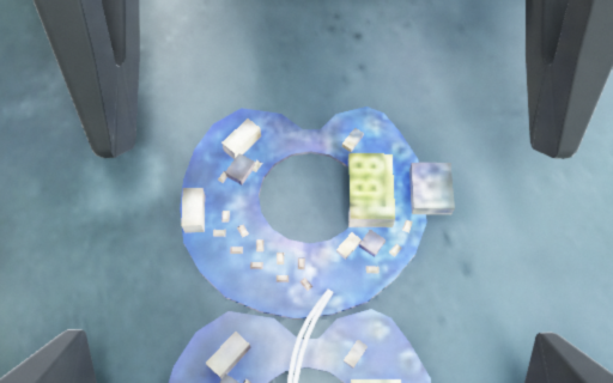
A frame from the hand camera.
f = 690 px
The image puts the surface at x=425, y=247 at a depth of 13 centimetres.
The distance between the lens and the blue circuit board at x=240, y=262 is 13 centimetres.
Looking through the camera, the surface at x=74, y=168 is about 14 centimetres away.
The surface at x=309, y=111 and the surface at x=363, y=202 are 3 centimetres apart.
